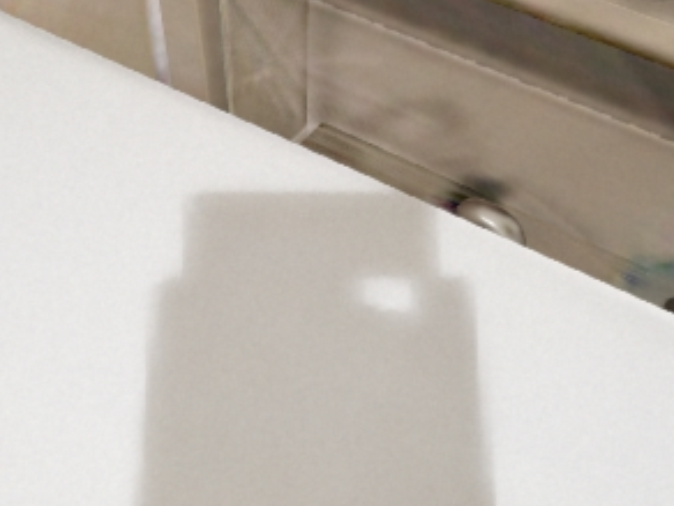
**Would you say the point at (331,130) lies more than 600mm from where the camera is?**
yes

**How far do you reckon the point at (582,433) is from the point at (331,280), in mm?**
121mm

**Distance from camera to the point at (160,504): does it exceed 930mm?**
no

